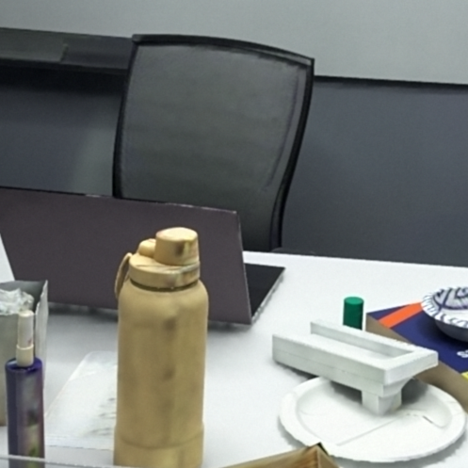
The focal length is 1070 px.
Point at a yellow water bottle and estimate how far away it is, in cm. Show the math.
Pixel: (173, 392)
Endpoints: (117, 349), (206, 351)
Size in the image = sqrt((206 - 117)^2 + (351 - 349)^2) = 89 px
True size ≈ 9.0 cm
Distance = focal length * true size / size in the image = 1070 * 9.0 / 89 = 108.2 cm
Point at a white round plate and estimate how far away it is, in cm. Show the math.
Pixel: (355, 427)
Endpoints: (279, 418), (467, 422)
Size in the image = sqrt((467 - 279)^2 + (422 - 418)^2) = 188 px
True size ≈ 22.0 cm
Distance = focal length * true size / size in the image = 1070 * 22.0 / 188 = 125.2 cm
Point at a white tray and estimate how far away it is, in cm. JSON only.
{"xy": [366, 360], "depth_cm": 130.6}
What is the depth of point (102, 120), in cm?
287.7
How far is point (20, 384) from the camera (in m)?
1.067
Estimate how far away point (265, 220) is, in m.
2.452
